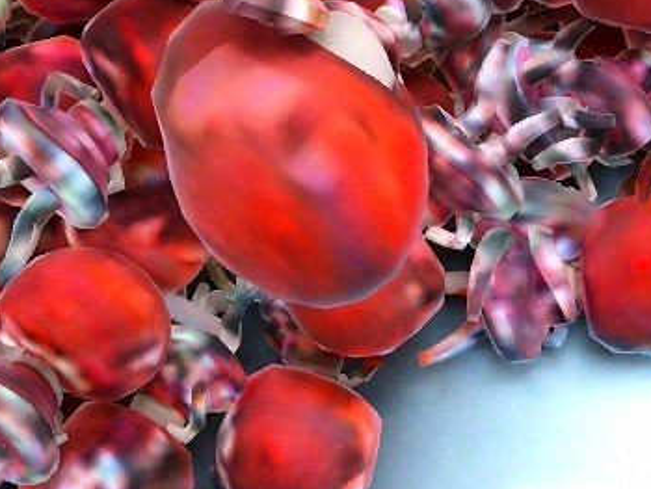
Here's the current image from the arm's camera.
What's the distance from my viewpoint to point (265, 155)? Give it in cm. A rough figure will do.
8 cm

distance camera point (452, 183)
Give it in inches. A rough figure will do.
7 in

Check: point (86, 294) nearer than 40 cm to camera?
yes

